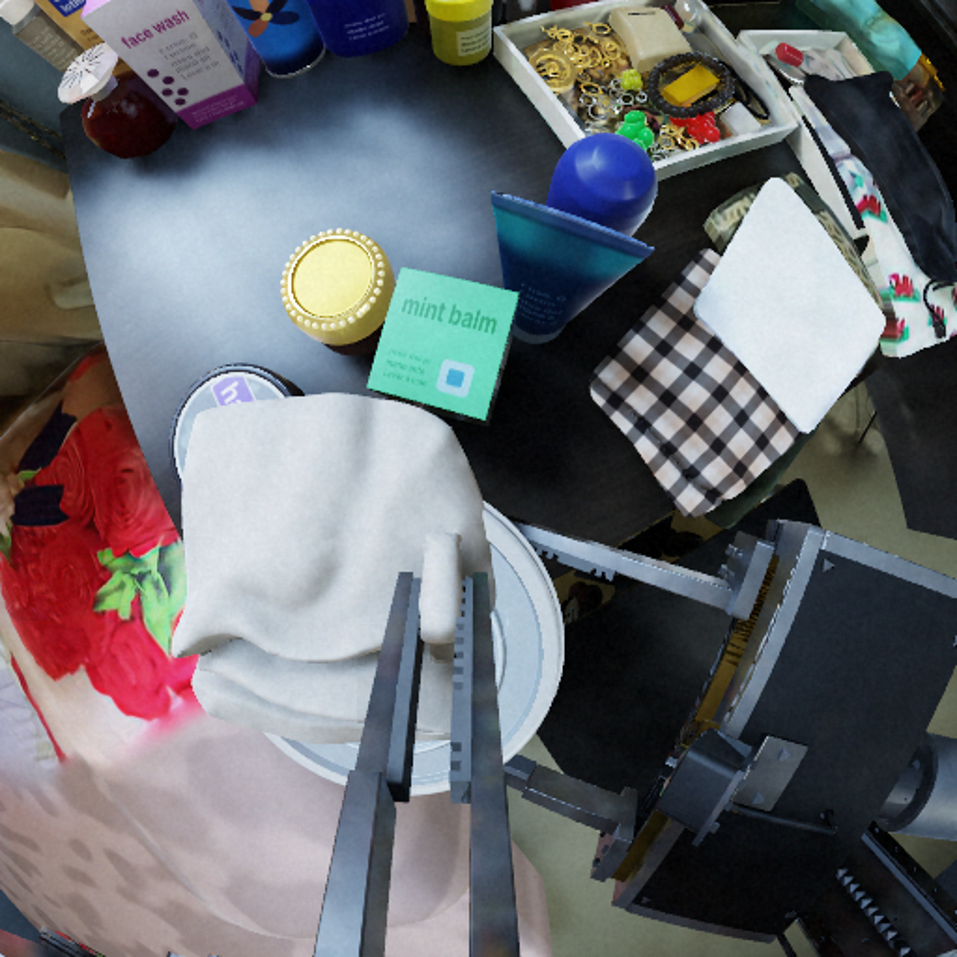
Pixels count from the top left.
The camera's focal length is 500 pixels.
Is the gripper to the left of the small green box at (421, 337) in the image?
No.
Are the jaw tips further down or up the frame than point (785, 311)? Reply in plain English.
In the frame, the jaw tips appear further down.
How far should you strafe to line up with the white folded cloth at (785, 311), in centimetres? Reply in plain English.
Seen from the wrist camera, the white folded cloth at (785, 311) is offset from the fingertips by 17.6 centimetres to the right.
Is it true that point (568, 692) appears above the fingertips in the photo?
No.
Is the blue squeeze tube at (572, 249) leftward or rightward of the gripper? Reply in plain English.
To bring the tool in line with the blue squeeze tube at (572, 249), nudge it right.
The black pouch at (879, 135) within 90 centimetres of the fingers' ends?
Yes.
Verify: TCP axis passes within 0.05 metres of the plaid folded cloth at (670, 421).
No.
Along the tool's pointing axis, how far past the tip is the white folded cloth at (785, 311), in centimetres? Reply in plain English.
The approach depth from the fingertips to the white folded cloth at (785, 311) is about 14.8 centimetres.
